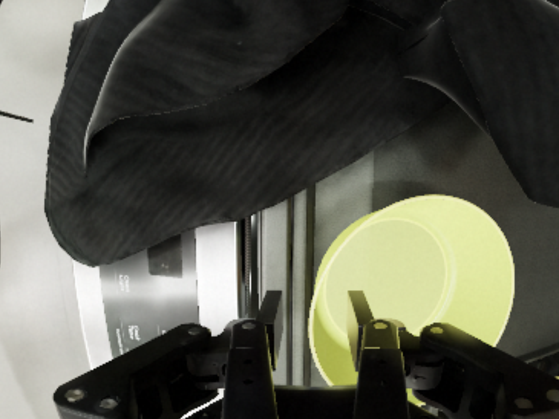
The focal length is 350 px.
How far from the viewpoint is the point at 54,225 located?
205mm

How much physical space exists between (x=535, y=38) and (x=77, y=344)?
1469mm

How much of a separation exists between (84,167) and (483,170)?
0.829 feet

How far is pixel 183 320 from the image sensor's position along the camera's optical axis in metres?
0.219

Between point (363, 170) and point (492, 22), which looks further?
point (363, 170)

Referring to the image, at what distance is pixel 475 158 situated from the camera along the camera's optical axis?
202 millimetres

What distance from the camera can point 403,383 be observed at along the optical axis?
0.073 metres

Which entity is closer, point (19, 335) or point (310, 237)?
point (310, 237)

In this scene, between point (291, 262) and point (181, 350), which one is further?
point (291, 262)

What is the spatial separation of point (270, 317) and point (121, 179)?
0.129 meters

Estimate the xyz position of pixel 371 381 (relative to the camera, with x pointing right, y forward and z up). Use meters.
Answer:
(0.021, 0.074, -0.041)

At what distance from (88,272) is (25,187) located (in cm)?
113.1

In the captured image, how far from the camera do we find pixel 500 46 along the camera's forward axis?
0.309 ft

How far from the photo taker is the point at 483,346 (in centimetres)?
8.9

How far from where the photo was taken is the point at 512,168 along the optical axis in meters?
0.108

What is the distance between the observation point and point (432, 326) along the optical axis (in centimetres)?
10.7

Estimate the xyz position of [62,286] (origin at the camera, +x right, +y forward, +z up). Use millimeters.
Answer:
(-795, 1100, -280)

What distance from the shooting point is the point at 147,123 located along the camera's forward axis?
7.55 inches

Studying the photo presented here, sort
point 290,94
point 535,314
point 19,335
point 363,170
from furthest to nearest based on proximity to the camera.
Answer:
point 19,335, point 535,314, point 363,170, point 290,94

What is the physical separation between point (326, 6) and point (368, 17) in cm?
3.3

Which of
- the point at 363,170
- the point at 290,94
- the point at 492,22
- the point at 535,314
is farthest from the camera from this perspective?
the point at 535,314

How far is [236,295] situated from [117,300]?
3.57 inches

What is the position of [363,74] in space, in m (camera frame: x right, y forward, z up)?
(0.044, 0.174, 0.072)
